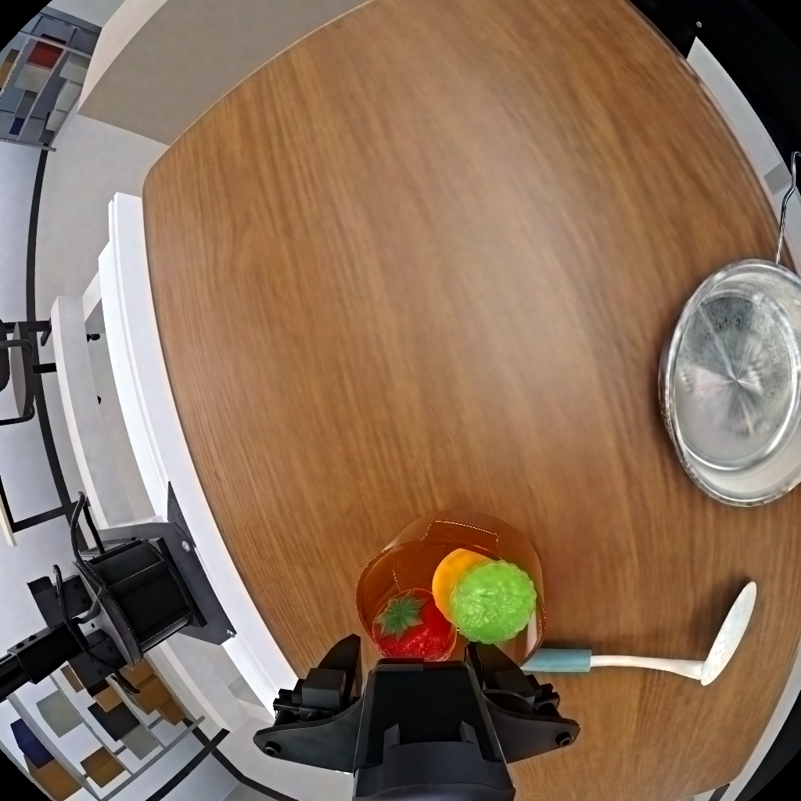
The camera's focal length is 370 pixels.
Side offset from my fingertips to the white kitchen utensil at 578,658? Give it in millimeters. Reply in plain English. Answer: To be in line with the white kitchen utensil at 578,658, the fingertips should slide 85 millimeters to the right.
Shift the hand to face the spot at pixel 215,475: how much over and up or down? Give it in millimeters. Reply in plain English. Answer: Getting the TCP in line with the spot at pixel 215,475 takes 134 millimeters to the left and 73 millimeters up.
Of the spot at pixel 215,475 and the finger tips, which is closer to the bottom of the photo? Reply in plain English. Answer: The finger tips are closer to the bottom edge than the spot at pixel 215,475.
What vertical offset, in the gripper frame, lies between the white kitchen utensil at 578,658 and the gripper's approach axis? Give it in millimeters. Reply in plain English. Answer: In the eye-in-hand camera, the up/down gap between the gripper's aim and the white kitchen utensil at 578,658 is 17 millimeters down.
